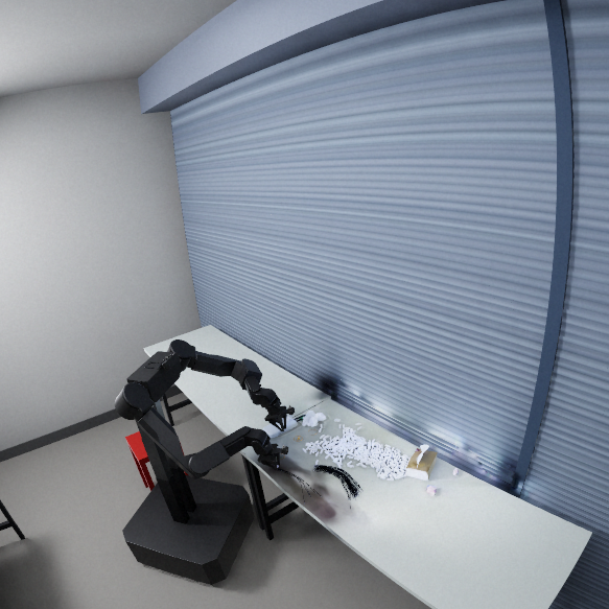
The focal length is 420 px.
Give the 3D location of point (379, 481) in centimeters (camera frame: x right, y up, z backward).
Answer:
(31.6, -74.4, -162.8)

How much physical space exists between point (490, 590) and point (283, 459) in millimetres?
1070

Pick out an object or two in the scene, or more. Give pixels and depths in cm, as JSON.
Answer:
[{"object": "brown box", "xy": [423, 465], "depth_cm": 160.7}]

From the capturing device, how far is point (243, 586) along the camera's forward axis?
6.109ft

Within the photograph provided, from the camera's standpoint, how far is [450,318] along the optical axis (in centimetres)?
157.1

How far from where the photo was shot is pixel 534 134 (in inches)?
42.53

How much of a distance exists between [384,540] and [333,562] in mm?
868

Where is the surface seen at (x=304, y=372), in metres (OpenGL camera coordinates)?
(0.000, -0.421, -2.559)

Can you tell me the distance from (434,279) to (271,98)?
1295mm

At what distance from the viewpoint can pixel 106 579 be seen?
1851 millimetres

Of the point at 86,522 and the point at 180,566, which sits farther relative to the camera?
the point at 86,522

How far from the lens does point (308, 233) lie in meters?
2.123

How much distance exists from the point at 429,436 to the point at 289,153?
156.5 cm

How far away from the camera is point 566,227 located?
3.537 feet

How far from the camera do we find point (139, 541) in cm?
188.8

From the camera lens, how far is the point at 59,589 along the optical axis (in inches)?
67.94

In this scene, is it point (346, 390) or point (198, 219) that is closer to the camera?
point (346, 390)

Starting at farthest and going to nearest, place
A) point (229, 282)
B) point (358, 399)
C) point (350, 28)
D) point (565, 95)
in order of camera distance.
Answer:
point (229, 282)
point (358, 399)
point (350, 28)
point (565, 95)
